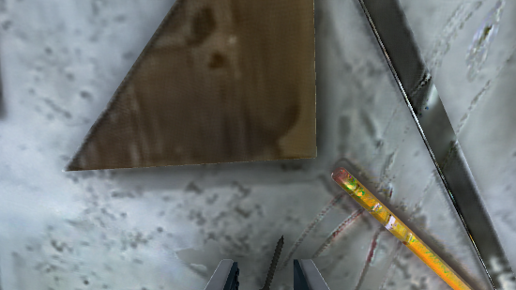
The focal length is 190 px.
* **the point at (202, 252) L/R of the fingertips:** Left.
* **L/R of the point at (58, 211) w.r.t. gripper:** Left.
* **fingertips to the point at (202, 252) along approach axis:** 0.016 m.
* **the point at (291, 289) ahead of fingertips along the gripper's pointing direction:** 0.024 m.
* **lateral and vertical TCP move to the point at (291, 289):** 0.015 m right, 0.018 m down.
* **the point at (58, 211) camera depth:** 0.100 m.
